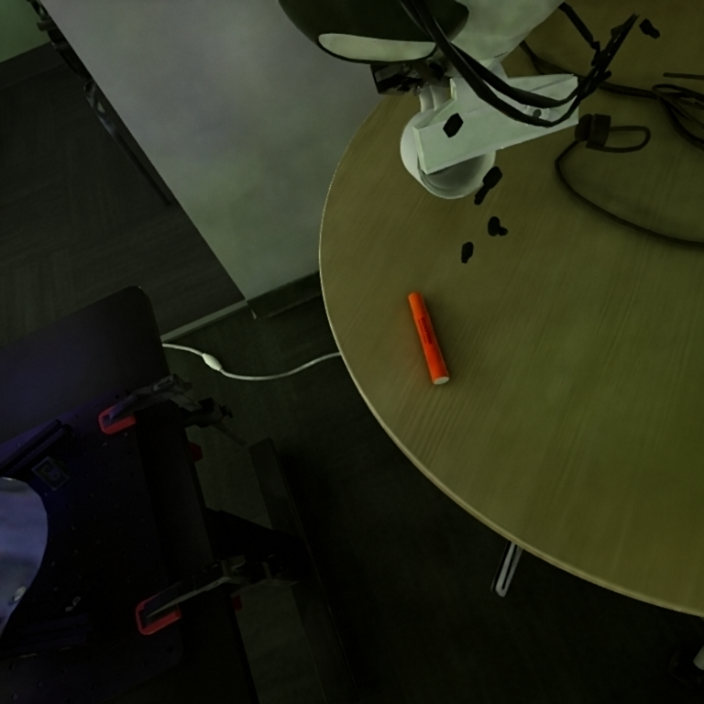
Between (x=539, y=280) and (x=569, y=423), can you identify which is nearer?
(x=569, y=423)

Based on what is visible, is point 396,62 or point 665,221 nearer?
point 396,62

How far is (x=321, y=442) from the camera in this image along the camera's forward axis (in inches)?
52.30

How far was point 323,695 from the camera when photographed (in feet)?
3.520

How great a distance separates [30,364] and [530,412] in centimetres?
62.3

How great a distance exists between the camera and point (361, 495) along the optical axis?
49.08 inches

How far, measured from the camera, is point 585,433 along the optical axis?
0.502 metres

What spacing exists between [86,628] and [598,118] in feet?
2.478

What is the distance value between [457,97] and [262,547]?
782 millimetres

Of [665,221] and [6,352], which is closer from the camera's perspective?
[665,221]

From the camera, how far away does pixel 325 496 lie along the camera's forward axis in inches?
49.69

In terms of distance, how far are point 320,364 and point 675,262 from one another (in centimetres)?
99.1

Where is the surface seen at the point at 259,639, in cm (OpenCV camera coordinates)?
(-21.2, 66.1, 114.4)

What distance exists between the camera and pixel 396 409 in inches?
21.66

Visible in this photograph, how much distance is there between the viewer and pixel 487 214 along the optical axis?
0.645 meters

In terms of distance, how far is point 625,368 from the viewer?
524 mm

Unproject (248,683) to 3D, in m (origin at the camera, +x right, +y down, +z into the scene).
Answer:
(-0.092, 0.296, 0.444)
